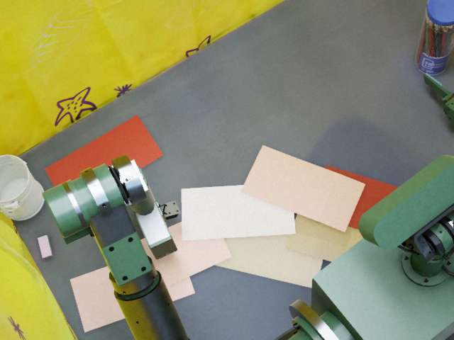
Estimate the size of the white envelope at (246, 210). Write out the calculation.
Real size ≈ 19.9 cm
Endpoints: (181, 214), (283, 208)
Size in the image = √((283 − 181)² + (214 − 208)²) = 102 px
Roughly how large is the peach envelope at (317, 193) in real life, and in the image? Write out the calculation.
Real size ≈ 21.8 cm
Endpoints: (251, 167), (355, 208)
Size in the image = √((355 − 251)² + (208 − 167)²) = 112 px
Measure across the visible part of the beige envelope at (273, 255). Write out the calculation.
Real size ≈ 18.6 cm
Endpoints: (226, 244), (321, 266)
Size in the image = √((321 − 226)² + (266 − 244)²) = 98 px
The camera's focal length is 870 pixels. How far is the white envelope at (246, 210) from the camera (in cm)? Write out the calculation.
Distance = focal length × real size ÷ size in the image = 870 × 19.9 ÷ 102 = 169.7 cm
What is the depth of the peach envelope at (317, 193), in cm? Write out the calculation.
Distance = focal length × real size ÷ size in the image = 870 × 21.8 ÷ 112 = 169.3 cm
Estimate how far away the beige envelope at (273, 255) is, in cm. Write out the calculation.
Distance = focal length × real size ÷ size in the image = 870 × 18.6 ÷ 98 = 165.1 cm
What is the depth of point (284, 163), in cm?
173.5
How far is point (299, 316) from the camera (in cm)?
123.6
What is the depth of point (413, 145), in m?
1.730
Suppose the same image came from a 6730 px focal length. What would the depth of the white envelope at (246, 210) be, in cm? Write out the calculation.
Distance = focal length × real size ÷ size in the image = 6730 × 19.9 ÷ 102 = 1313.0 cm
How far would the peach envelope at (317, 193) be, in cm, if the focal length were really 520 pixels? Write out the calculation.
Distance = focal length × real size ÷ size in the image = 520 × 21.8 ÷ 112 = 101.2 cm
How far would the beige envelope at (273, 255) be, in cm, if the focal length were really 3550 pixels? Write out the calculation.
Distance = focal length × real size ÷ size in the image = 3550 × 18.6 ÷ 98 = 673.8 cm
